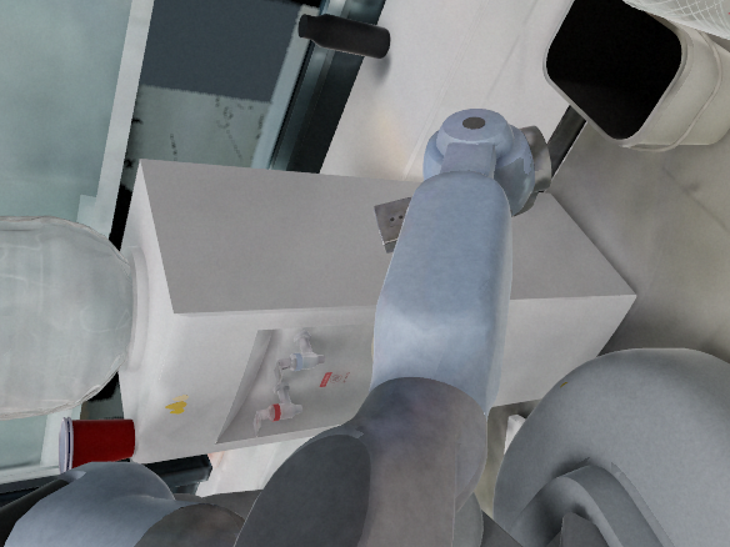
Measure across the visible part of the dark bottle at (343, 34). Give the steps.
True size ≈ 17.8 cm
Edge pixels: (298, 25), (389, 43)
Size in the image = √((389 − 298)² + (43 − 25)²) = 93 px
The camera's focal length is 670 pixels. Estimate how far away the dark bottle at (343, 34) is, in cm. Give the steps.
Distance from the camera = focal length × true size / size in the image = 670 × 17.8 / 93 = 128.2 cm
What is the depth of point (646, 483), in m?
0.90
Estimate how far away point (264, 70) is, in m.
1.38
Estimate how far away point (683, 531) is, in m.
0.86
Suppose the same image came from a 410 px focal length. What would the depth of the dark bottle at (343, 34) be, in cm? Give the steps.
Distance from the camera = focal length × true size / size in the image = 410 × 17.8 / 93 = 78.5 cm
